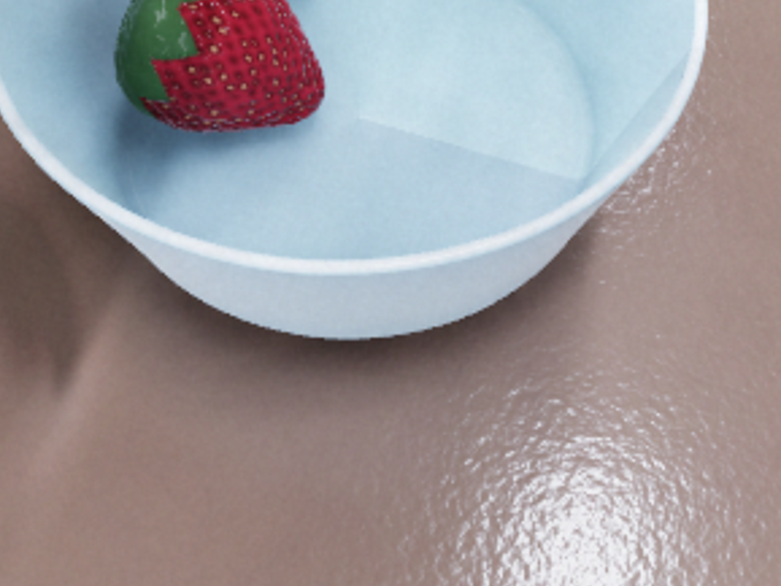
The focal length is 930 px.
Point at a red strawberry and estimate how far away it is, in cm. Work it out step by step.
Pixel: (233, 20)
Endpoints: (116, 40), (307, 40)
Size in pixels = 307 - 116 = 191 px
Real size ≈ 3.4 cm
Distance = focal length * real size / size in pixels = 930 * 3.4 / 191 = 16.6 cm
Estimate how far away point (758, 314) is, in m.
0.172
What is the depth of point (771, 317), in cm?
17.1
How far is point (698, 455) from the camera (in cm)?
15.5
